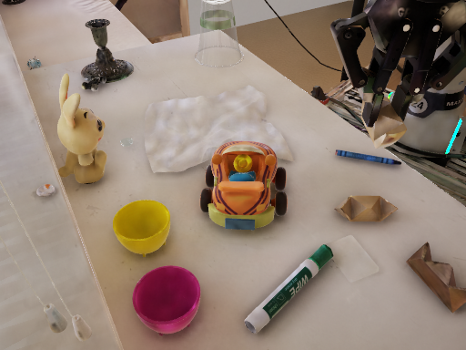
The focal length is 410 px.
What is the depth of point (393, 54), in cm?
34.7
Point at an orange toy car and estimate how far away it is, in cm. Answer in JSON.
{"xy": [238, 198], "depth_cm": 43.1}
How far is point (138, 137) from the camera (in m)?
0.60
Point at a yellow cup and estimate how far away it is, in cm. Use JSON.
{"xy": [139, 219], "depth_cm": 45.7}
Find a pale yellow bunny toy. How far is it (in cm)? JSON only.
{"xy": [82, 125], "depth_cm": 46.2}
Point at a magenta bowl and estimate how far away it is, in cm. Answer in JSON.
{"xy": [156, 291], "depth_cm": 38.8}
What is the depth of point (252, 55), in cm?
80.8
